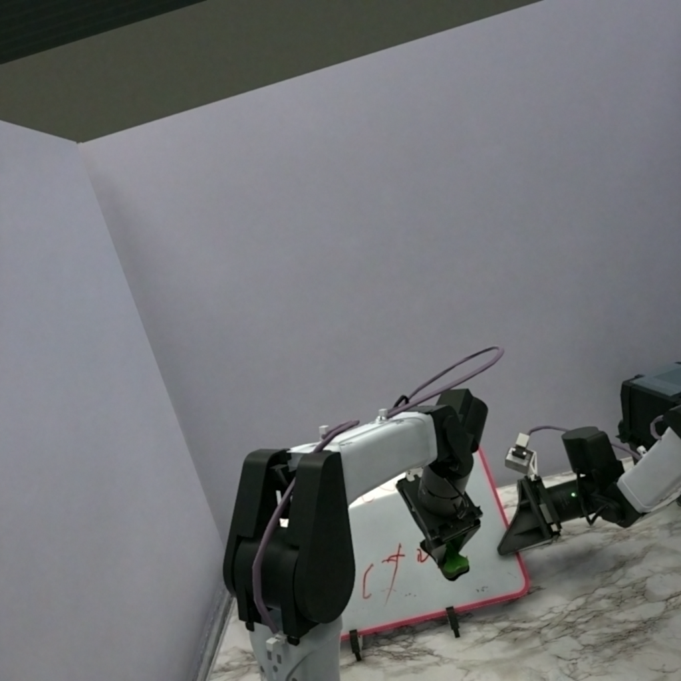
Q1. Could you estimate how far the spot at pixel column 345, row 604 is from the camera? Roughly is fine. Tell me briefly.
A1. About 43 centimeters from the camera.

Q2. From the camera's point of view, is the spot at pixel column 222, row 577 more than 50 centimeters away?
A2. yes

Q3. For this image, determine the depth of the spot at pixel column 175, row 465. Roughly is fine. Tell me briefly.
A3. 112 centimeters from the camera.

